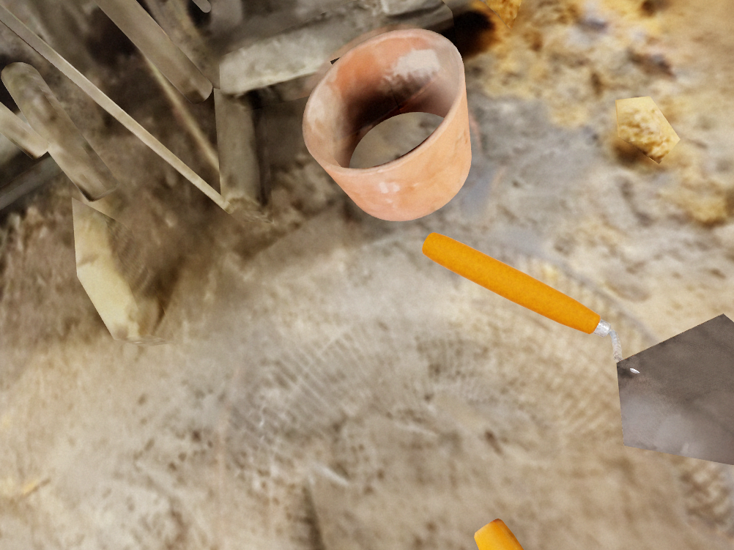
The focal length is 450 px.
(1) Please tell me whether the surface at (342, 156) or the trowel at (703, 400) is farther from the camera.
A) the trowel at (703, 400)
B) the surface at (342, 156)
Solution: B) the surface at (342, 156)
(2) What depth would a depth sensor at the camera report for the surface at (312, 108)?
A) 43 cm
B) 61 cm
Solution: A) 43 cm
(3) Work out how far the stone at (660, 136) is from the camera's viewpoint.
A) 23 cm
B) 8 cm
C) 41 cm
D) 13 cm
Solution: C) 41 cm
